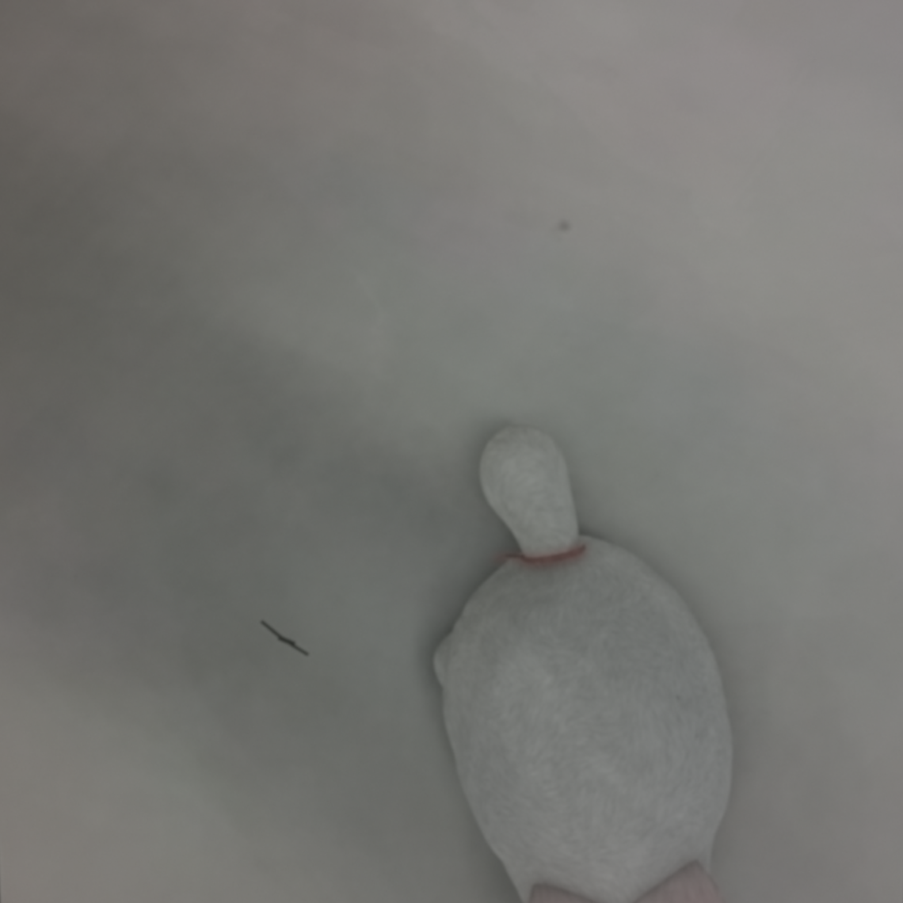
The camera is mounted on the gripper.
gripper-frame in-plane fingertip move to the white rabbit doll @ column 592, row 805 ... 3.1cm right, 4.9cm down
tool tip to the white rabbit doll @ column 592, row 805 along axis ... 12.9cm
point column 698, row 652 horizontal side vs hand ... Right
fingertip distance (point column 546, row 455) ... 15.9cm
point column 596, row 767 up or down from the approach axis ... Down
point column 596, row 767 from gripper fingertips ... 13.8cm
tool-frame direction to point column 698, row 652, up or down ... Down
